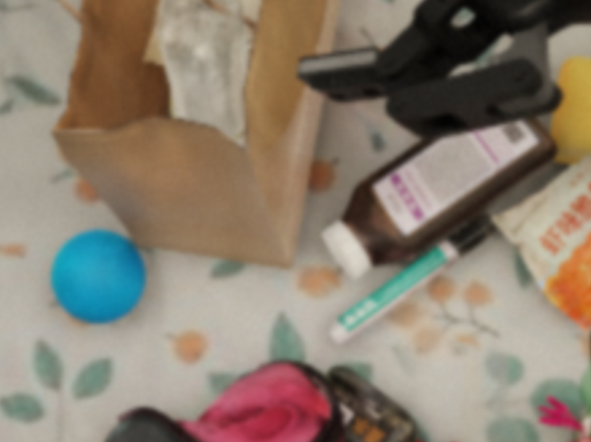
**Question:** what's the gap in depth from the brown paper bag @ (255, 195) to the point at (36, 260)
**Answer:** 17.3 cm

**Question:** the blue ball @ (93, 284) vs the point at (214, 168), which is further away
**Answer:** the blue ball @ (93, 284)

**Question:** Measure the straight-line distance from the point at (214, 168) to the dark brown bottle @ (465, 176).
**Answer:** 21.4 cm

